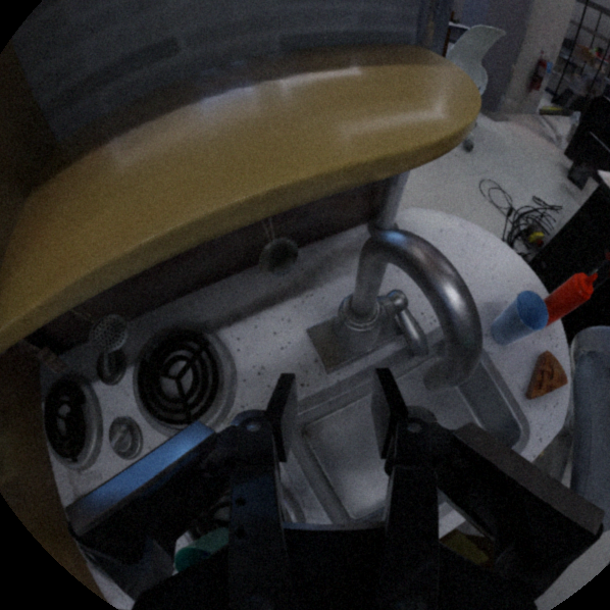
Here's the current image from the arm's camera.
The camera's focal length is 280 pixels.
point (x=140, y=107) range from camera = 9.7 cm.
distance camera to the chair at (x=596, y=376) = 31.8 cm.
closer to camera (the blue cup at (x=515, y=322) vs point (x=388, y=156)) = Point (x=388, y=156).
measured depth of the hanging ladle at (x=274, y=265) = 25.5 cm.
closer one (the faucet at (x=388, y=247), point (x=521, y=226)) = The faucet at (x=388, y=247).
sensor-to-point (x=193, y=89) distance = 9.7 cm.
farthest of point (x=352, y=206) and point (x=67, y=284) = Point (x=352, y=206).
